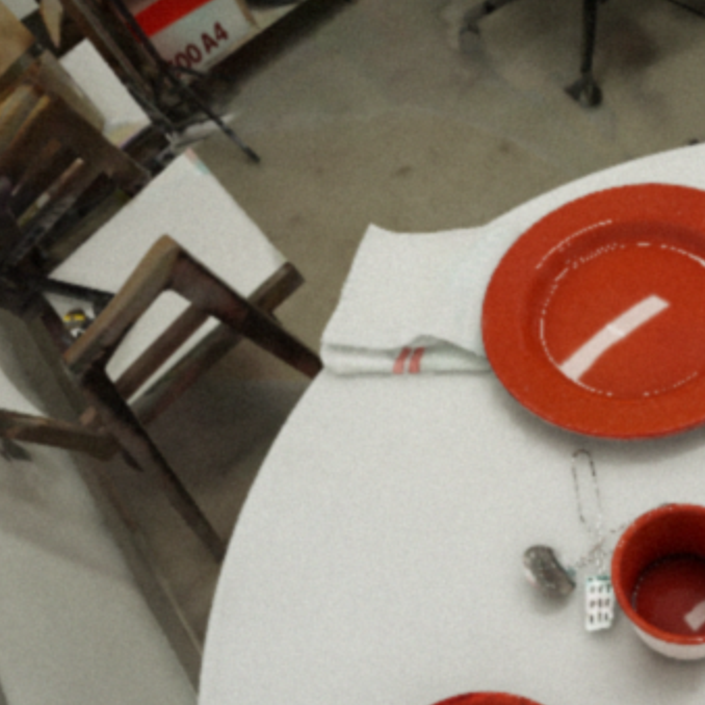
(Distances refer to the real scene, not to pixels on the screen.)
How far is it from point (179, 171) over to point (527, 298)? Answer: From point (179, 171) to point (527, 298) it is 103 cm.
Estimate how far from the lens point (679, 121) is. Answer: Point (679, 121) lies at roughly 171 cm from the camera.
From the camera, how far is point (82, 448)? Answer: In camera coordinates, point (82, 448) has a depth of 125 cm.
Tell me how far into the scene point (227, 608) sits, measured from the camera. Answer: The picture puts point (227, 608) at a depth of 61 cm.
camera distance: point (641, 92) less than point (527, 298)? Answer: no
